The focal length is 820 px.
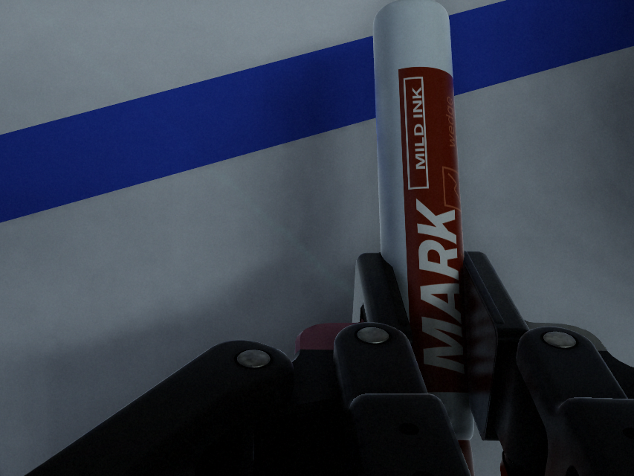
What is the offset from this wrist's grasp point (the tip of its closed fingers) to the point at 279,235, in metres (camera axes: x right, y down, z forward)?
(-0.030, -0.012, 0.025)

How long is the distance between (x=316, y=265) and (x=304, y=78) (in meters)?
0.05

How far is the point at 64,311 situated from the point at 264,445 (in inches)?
3.46

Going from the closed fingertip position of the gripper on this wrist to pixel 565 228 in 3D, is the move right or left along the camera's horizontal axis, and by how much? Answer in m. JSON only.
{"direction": "right", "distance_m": 0.041}

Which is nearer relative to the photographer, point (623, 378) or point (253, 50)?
point (623, 378)

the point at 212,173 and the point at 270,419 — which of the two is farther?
the point at 212,173

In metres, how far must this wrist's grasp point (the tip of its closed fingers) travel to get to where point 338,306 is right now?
0.03

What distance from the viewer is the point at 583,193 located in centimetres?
20.7

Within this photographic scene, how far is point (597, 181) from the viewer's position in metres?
0.21

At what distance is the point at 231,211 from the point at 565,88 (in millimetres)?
93

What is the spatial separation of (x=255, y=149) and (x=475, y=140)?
0.06 metres

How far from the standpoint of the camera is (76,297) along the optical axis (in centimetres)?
19.0

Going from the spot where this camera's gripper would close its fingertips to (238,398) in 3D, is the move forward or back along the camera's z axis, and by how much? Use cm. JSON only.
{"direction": "back", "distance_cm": 6.1}

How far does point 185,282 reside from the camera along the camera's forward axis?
19.3 centimetres

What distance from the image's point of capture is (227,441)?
120 millimetres

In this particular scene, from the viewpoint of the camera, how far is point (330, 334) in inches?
5.50

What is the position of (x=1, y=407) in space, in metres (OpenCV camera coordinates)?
(-0.071, 0.038, 0.181)

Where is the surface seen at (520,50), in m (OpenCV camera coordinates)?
(0.054, -0.050, 0.217)

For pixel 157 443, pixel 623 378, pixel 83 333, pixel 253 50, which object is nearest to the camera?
pixel 157 443

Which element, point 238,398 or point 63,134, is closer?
point 238,398

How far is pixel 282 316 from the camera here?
192 millimetres

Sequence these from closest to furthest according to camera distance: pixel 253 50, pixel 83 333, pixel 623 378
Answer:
pixel 623 378, pixel 83 333, pixel 253 50

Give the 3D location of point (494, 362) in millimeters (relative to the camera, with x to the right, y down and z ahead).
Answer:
(30, 21, 137)

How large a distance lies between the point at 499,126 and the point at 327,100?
45 mm

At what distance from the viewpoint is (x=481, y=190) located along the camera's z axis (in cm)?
20.5

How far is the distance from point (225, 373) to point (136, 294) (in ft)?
0.27

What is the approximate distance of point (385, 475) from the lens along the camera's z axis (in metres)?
0.09
